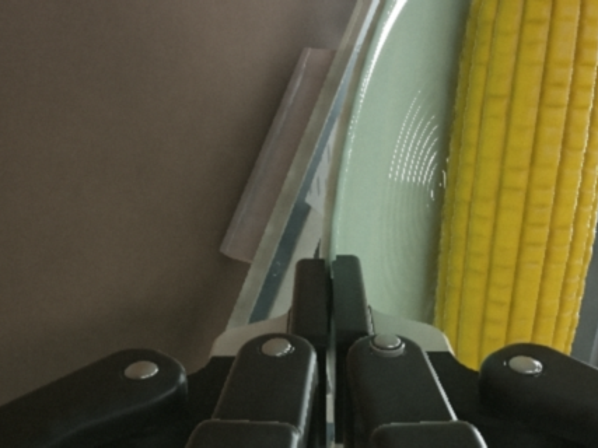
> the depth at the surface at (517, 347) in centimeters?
8.4
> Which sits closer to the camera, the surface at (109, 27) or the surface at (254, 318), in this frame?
surface at (109, 27)
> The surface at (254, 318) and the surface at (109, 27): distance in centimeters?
13.8
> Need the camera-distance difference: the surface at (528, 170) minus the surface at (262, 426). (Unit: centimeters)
10.8
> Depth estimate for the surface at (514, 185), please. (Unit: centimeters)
17.2
